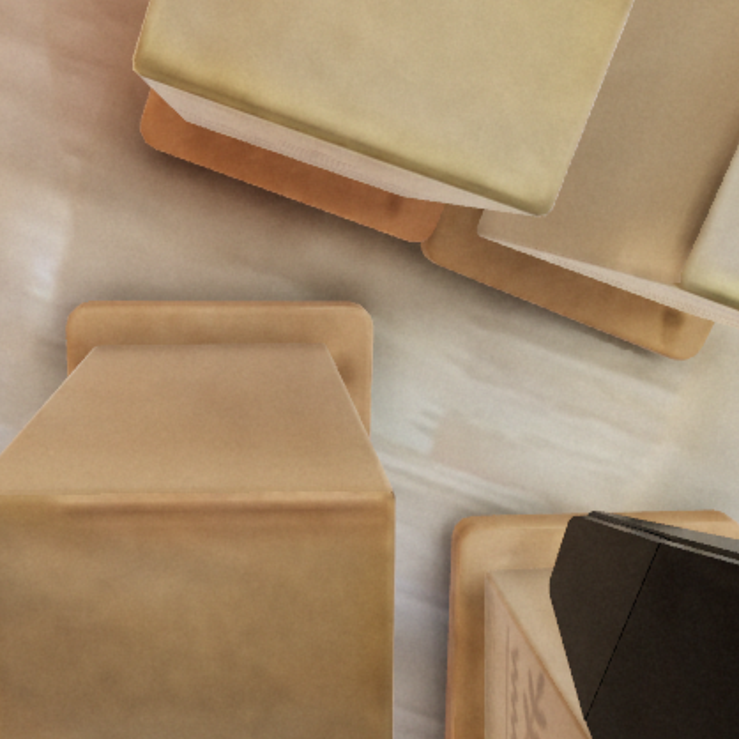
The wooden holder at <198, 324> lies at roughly 16.2 cm from the camera.
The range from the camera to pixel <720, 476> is 19.0 cm.
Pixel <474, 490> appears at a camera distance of 18.4 cm.
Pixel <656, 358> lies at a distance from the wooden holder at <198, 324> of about 8.8 cm.
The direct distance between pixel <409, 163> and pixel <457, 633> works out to 12.0 cm.
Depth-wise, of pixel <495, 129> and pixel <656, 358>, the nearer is pixel <495, 129>.
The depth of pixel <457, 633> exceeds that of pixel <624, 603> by 10.4 cm.
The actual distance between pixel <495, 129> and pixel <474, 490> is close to 10.8 cm.
